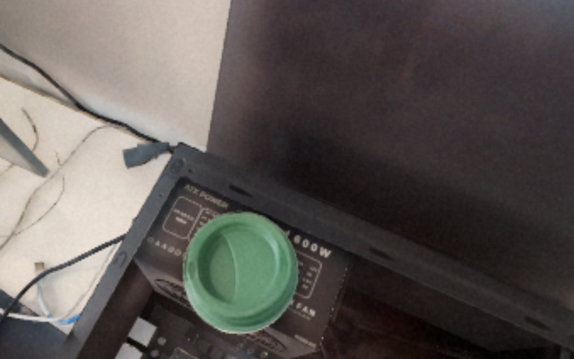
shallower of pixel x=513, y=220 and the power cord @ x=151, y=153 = pixel x=513, y=220
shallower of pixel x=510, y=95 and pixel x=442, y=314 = pixel x=510, y=95
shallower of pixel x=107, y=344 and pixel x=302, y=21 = pixel x=302, y=21
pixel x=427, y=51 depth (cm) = 27.3
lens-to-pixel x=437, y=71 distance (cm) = 28.2
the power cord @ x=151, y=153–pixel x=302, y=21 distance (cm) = 34.0
